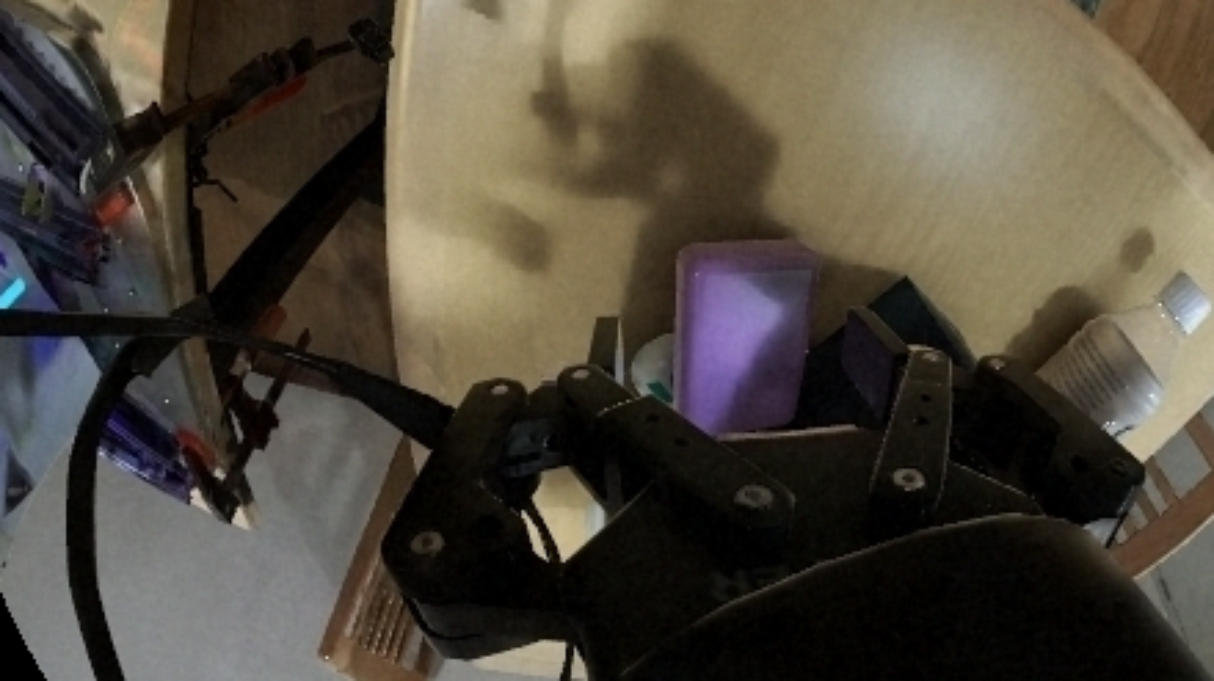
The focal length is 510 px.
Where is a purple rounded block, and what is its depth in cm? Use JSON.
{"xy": [740, 379], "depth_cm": 18.6}
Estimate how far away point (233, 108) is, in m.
0.191
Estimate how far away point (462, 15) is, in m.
0.126
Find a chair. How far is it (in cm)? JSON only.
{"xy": [1190, 519], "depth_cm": 42.9}
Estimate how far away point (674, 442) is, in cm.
8.5
